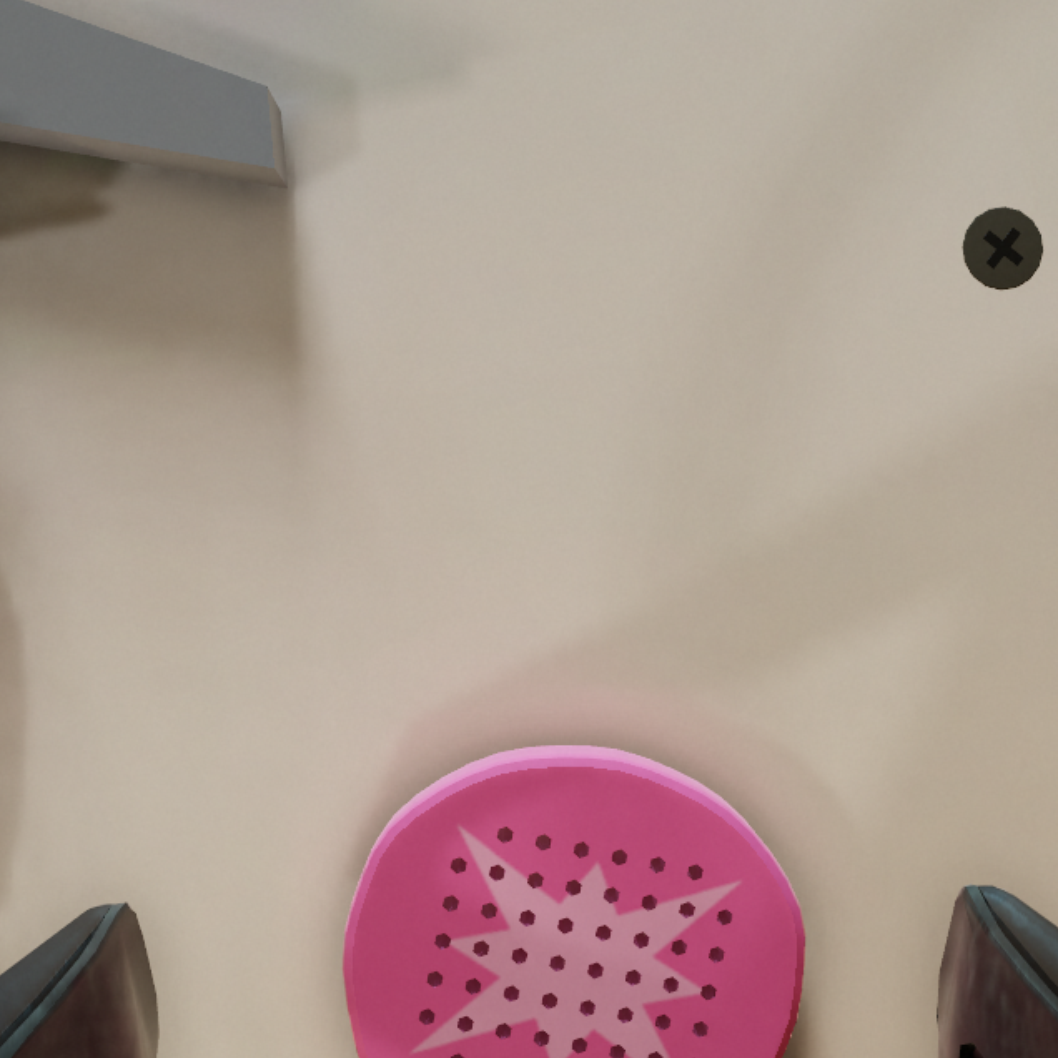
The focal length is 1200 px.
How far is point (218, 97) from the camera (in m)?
0.109
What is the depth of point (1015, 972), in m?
0.084
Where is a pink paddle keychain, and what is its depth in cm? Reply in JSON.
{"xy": [561, 884], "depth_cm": 11.1}
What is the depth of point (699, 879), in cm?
11.2
